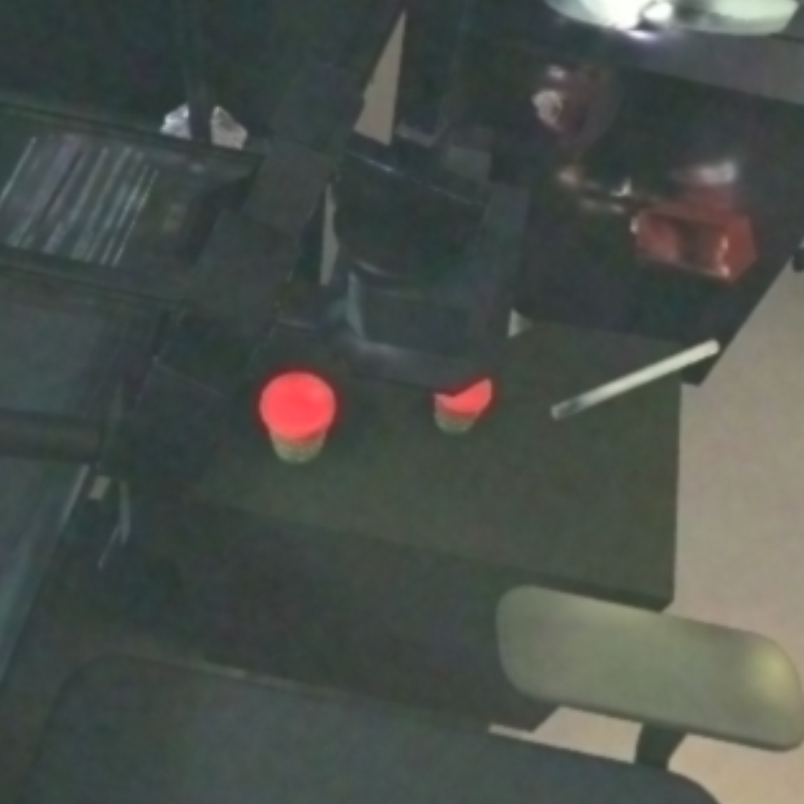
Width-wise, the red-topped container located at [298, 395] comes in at 6.3cm.
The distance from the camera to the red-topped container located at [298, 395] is 85.3cm.
